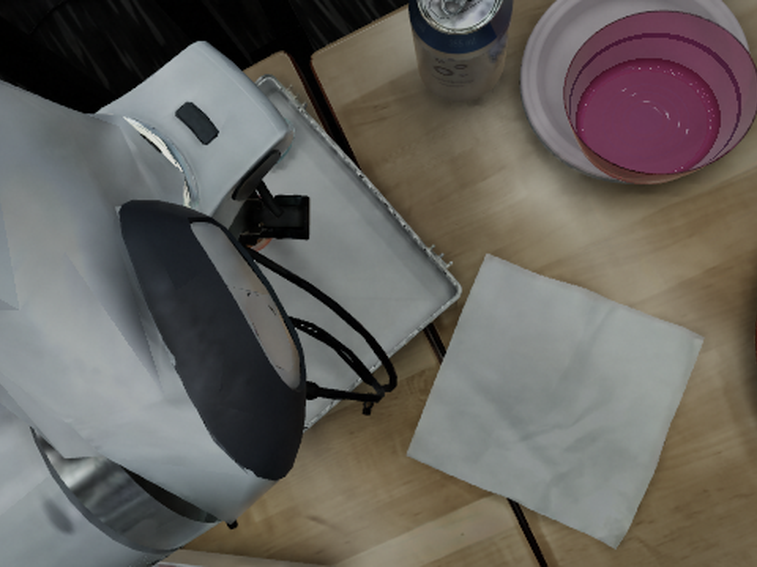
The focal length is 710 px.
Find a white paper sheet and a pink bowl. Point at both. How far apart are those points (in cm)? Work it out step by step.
White paper sheet: at (507, 413), depth ≈ 53.4 cm
Pink bowl: at (699, 85), depth ≈ 50.7 cm
Gap in the image plane ≈ 27.1 cm
Depth gap = 53.4 − 50.7 = 2.7 cm
Total distance = √(gap in the image plane² + depth gap²) = √(27.1² + 2.7²) = 27.2 cm
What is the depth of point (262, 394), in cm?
22.7
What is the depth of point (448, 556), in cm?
53.7
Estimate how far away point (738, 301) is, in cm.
51.0
